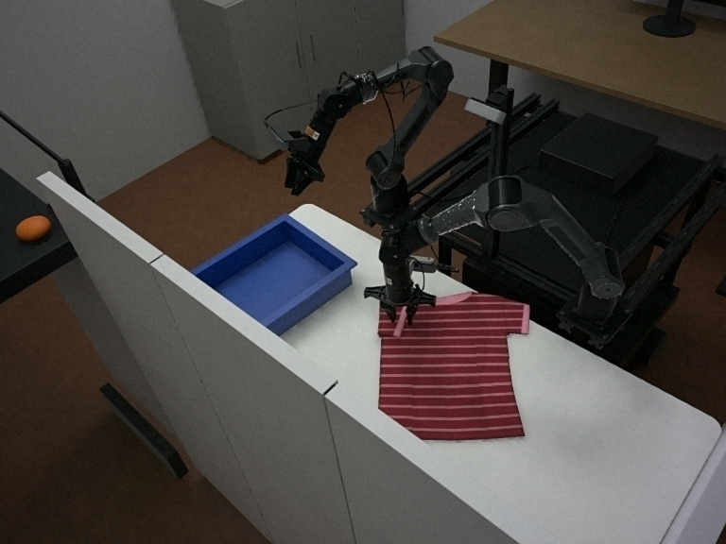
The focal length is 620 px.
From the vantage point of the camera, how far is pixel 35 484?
2.082 meters

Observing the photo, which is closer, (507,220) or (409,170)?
(507,220)

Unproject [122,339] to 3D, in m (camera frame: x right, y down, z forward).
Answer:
(-0.634, 0.178, 1.630)

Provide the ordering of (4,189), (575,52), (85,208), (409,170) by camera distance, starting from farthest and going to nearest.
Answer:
1. (409,170)
2. (575,52)
3. (4,189)
4. (85,208)

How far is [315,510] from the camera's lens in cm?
119.6

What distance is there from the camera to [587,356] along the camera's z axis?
1361 mm

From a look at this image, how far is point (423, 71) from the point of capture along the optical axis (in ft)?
4.592

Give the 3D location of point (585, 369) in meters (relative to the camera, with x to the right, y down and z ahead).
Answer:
(0.481, 0.212, 1.337)

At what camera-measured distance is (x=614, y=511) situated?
1116mm

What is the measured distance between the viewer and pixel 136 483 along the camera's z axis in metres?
2.054

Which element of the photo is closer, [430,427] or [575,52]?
[430,427]

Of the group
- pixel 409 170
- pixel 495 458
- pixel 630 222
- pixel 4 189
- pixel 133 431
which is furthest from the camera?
pixel 409 170

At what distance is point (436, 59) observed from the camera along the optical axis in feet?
4.610

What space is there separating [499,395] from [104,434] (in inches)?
60.47

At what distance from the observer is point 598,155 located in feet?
5.681

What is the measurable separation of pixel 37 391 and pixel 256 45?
5.889 ft

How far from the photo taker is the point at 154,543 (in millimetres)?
1904

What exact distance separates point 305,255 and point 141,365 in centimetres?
51.3

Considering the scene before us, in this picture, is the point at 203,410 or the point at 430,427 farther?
the point at 203,410

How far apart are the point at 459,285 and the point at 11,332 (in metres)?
2.020

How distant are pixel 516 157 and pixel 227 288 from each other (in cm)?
94.7

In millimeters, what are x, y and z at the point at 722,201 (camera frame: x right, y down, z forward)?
(945, -185, 1624)

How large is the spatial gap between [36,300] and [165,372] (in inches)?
63.62
